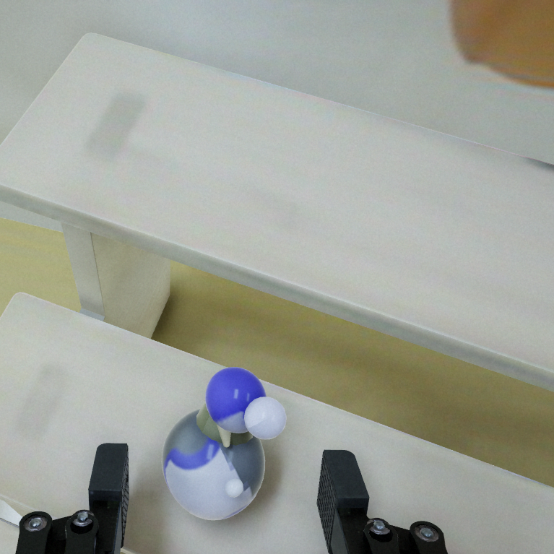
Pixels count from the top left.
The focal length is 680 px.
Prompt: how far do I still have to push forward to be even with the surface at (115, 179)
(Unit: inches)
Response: 1.6 inches

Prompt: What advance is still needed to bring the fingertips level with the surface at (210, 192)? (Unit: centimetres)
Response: 3.7 centimetres

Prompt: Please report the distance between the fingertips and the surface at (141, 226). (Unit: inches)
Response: 2.8 inches

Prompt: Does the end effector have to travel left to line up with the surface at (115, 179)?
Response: yes

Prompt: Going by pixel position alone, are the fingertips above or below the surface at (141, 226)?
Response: below

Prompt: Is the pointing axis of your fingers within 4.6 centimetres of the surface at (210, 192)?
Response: no

